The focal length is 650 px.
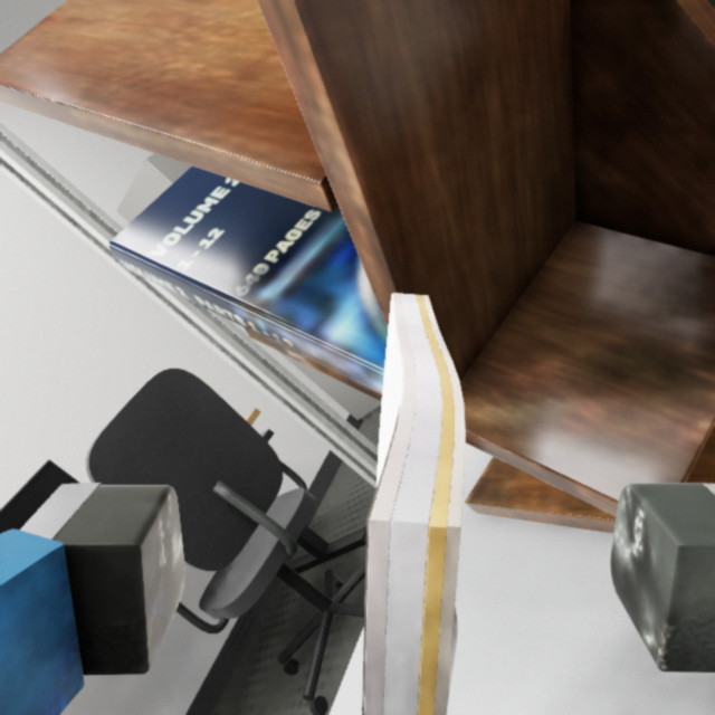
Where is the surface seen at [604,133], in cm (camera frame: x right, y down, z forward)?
(12.0, -10.8, 31.5)

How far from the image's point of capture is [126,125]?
0.28 metres

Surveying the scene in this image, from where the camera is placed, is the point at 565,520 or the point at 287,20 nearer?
the point at 287,20

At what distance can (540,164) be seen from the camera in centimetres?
30.4

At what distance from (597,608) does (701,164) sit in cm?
20.9

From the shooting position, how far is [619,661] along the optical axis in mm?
269

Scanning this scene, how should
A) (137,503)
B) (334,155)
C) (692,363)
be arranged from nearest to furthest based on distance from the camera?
(137,503)
(334,155)
(692,363)

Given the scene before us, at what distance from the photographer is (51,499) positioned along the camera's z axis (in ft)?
0.26

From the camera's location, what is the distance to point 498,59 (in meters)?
0.24

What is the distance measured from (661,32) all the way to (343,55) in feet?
0.52

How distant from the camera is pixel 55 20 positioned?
358mm

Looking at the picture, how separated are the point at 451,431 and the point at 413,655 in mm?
34

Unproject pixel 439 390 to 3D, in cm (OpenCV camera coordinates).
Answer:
(1.6, 0.6, 12.4)

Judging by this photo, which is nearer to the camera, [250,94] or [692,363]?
[250,94]

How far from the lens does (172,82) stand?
0.935 ft

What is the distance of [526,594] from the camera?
34.4 centimetres

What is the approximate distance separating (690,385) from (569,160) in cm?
12.6

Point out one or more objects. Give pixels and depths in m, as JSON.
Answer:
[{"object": "white rectangular slab", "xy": [413, 600], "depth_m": 0.083}]
